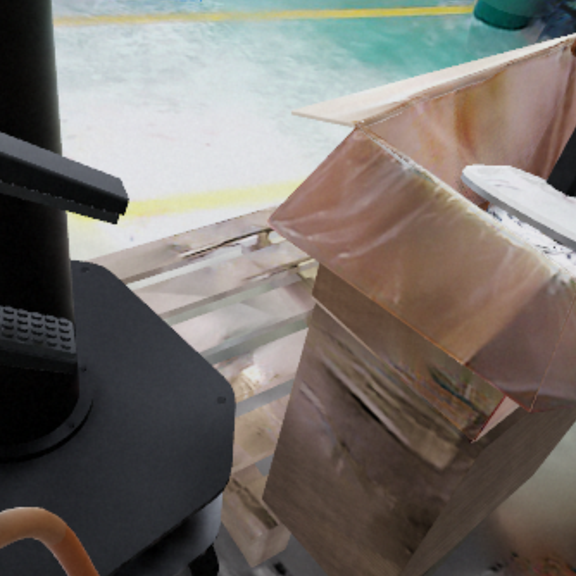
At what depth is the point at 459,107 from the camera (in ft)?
2.522

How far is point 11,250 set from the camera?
0.592m

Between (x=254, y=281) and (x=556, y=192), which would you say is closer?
(x=556, y=192)

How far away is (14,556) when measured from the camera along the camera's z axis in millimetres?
685

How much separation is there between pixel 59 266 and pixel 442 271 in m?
0.358

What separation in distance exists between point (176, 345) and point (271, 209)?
804mm

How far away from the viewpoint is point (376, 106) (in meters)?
0.705

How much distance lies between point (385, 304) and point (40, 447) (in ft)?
1.454

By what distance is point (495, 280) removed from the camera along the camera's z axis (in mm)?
565

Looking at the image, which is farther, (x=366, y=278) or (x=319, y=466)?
(x=319, y=466)

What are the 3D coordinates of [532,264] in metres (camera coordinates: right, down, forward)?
(0.190, -0.017, 0.557)

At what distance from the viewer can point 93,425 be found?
821 mm

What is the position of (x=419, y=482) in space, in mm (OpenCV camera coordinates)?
(147, 219, 772)

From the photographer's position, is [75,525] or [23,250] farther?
[75,525]

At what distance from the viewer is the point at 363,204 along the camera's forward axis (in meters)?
0.627

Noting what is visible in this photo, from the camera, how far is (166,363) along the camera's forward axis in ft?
2.999

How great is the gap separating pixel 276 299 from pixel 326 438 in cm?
60.3
